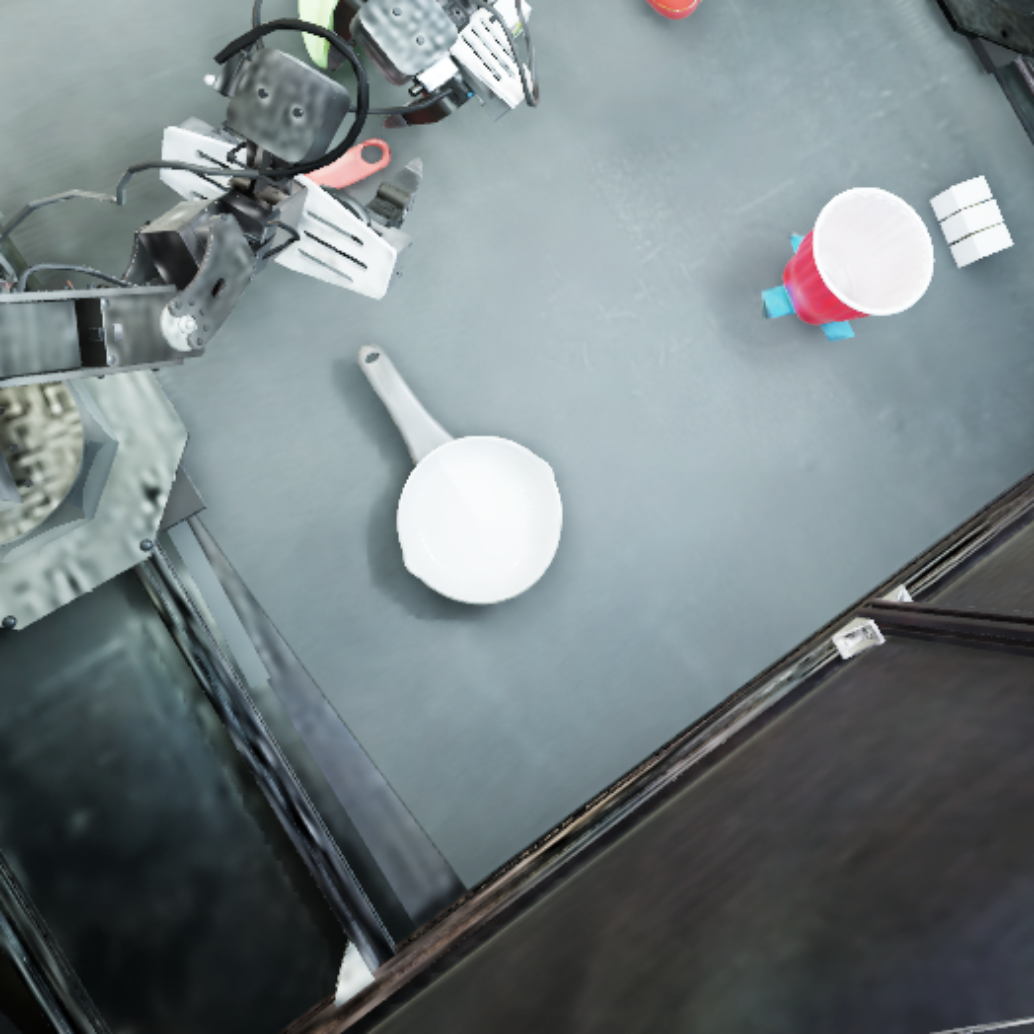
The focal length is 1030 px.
<question>camera to the white frying pan distance pls</question>
<answer>77.6 centimeters</answer>
<question>Can the hand, opened 20 centimeters, get around the red plastic cup? Reply YES or NO.</question>
<answer>YES</answer>
<question>So how far away from us is the red plastic cup in this picture?</question>
<answer>84.3 centimeters</answer>
